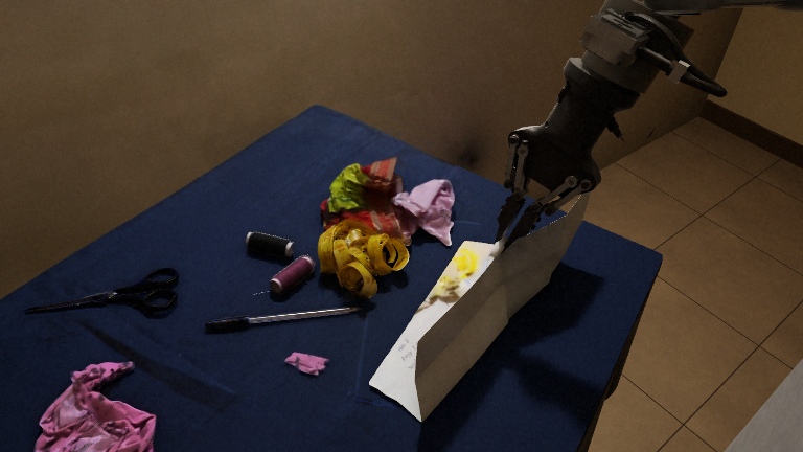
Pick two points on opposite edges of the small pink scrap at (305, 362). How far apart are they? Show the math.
Physical size ~ 4.0 cm
Endpoints: (287, 357), (325, 368)
Size in pixels = sqrt((325 - 287)**2 + (368 - 357)**2) = 40 px
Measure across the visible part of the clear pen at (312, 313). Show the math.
Physical size ~ 12.0 cm
Endpoints: (250, 320), (362, 308)
Size in pixels = sqrt((362 - 250)**2 + (320 - 308)**2) = 113 px
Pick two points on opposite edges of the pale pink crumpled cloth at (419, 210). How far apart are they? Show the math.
Physical size ~ 7.5 cm
Endpoints: (394, 210), (451, 212)
Size in pixels = sqrt((451 - 394)**2 + (212 - 210)**2) = 57 px
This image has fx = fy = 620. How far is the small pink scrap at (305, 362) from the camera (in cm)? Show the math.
Distance from the camera = focal length * physical size / size in pixels = 620 * 4.0 / 40 = 62.0 cm
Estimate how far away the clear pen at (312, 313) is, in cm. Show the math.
Distance from the camera = focal length * physical size / size in pixels = 620 * 12.0 / 113 = 65.8 cm
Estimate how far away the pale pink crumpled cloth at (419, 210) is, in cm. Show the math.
Distance from the camera = focal length * physical size / size in pixels = 620 * 7.5 / 57 = 81.6 cm
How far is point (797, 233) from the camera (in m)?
2.106
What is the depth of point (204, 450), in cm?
54.7
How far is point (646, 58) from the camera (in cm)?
46.3
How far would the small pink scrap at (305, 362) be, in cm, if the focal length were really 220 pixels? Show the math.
Distance from the camera = focal length * physical size / size in pixels = 220 * 4.0 / 40 = 22.0 cm
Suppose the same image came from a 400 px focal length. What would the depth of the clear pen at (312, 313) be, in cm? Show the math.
Distance from the camera = focal length * physical size / size in pixels = 400 * 12.0 / 113 = 42.5 cm
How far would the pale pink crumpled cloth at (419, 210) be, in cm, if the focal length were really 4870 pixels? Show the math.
Distance from the camera = focal length * physical size / size in pixels = 4870 * 7.5 / 57 = 640.8 cm
